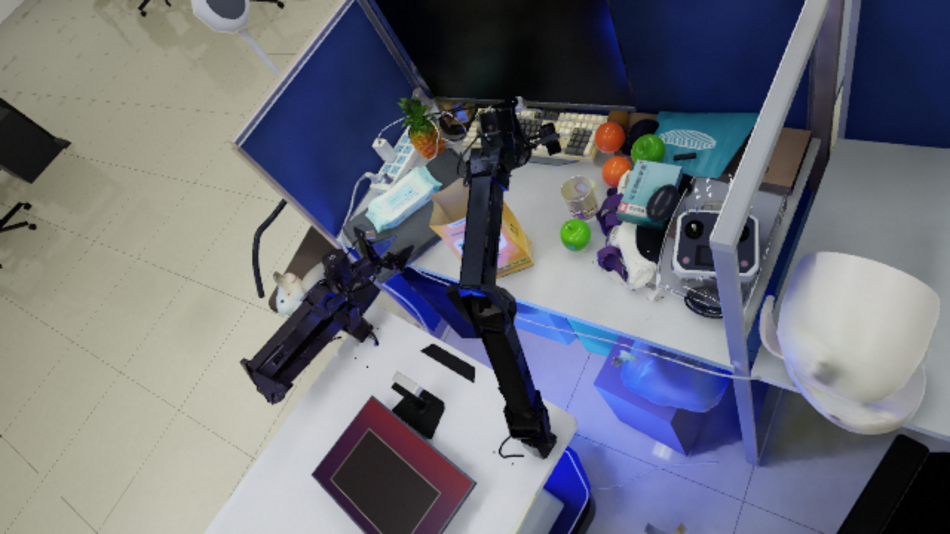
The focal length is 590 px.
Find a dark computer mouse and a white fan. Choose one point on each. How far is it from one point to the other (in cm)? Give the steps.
Dark computer mouse: pixel (665, 206), depth ≈ 126.6 cm
White fan: pixel (869, 381), depth ≈ 82.8 cm
Offset in the image plane ≈ 32.6 cm
Depth offset = 126.6 - 82.8 = 43.8 cm
Straight-line distance = √(offset in the image plane² + depth offset²) = √(32.6² + 43.8²) = 54.6 cm
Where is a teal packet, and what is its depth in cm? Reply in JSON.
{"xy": [696, 137], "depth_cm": 138.9}
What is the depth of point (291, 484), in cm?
142.4
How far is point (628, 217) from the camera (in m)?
1.321
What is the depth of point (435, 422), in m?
1.346
